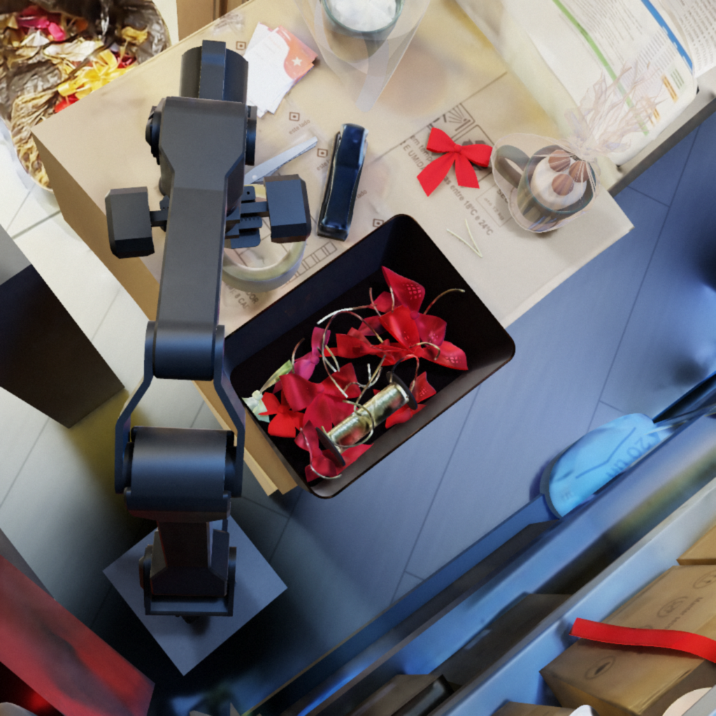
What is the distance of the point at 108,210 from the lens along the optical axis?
0.796 m

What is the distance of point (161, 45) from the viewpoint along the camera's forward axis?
5.887 ft

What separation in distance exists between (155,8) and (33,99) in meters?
0.310

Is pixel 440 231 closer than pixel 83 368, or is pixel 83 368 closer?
pixel 440 231

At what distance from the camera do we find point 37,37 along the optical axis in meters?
1.747

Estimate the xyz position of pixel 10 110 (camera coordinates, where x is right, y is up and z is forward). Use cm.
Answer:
(-71.4, 50.9, 178.9)

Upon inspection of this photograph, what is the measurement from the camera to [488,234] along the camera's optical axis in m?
1.059

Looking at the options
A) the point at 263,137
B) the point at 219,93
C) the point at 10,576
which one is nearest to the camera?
the point at 219,93

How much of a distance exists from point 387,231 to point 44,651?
1.984 ft

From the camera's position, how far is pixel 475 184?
3.502ft

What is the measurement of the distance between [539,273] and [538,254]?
0.024m

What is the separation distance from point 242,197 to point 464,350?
326mm

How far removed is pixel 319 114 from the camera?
1059 millimetres

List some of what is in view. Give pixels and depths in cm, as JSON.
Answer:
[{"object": "clear tape roll", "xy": [275, 280], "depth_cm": 89.2}, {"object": "gold cord spool", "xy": [380, 408], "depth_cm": 94.6}, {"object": "red ribbon", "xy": [655, 638], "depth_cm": 87.0}, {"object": "clear cellophane wrapped gift", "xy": [538, 169], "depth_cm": 96.5}, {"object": "black stapler", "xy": [350, 157], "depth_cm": 99.7}]

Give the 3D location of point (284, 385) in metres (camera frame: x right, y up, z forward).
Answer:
(-0.078, -0.030, 0.931)

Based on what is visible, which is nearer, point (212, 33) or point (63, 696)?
point (63, 696)

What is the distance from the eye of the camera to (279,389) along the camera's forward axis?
971 mm

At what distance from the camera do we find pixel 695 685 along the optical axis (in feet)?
2.609
